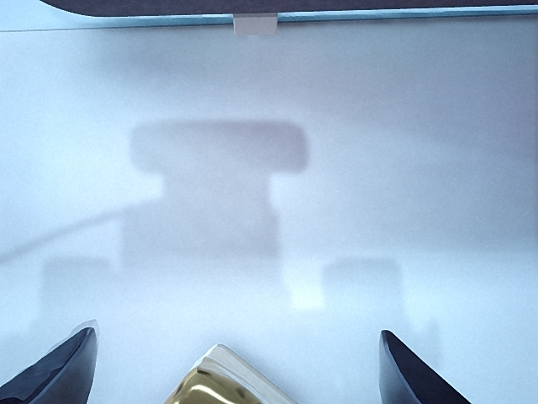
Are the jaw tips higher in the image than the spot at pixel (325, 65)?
Nope.
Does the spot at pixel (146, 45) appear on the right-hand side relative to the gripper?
nope
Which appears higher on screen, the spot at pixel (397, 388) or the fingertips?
In the photo, the fingertips appear higher than the spot at pixel (397, 388).
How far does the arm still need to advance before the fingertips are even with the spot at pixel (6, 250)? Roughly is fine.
About 3 inches along the axis.
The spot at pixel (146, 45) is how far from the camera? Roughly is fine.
Somewhere near 8 inches.
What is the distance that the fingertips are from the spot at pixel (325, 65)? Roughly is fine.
The spot at pixel (325, 65) is 6 inches away.
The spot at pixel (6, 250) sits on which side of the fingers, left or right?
Looks like left.
